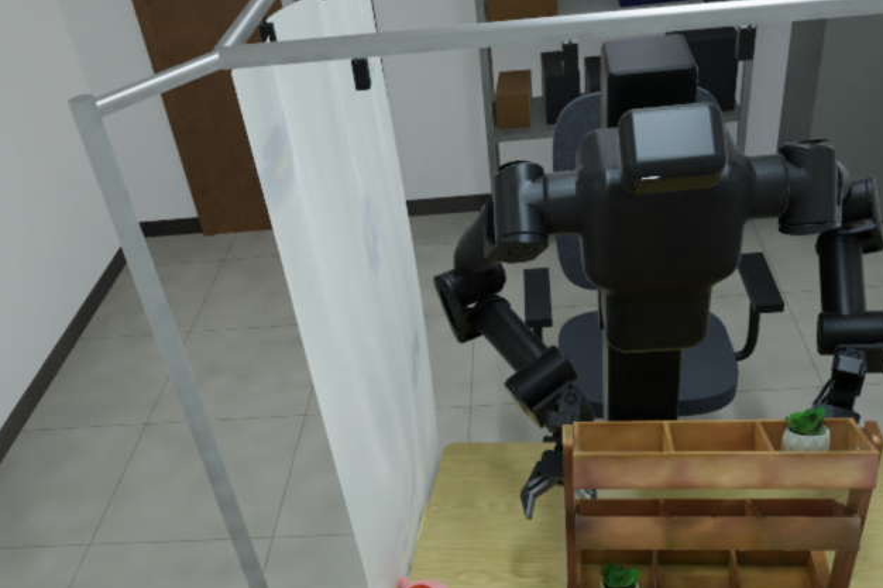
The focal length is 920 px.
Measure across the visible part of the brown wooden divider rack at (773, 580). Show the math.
Real size ≈ 42.6 cm
Opposite edges: (567, 554), (857, 554)
Size in pixels = 857 - 567 = 290 px
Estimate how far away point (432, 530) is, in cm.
177.6
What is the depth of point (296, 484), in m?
3.036
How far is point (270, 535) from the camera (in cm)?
286.7
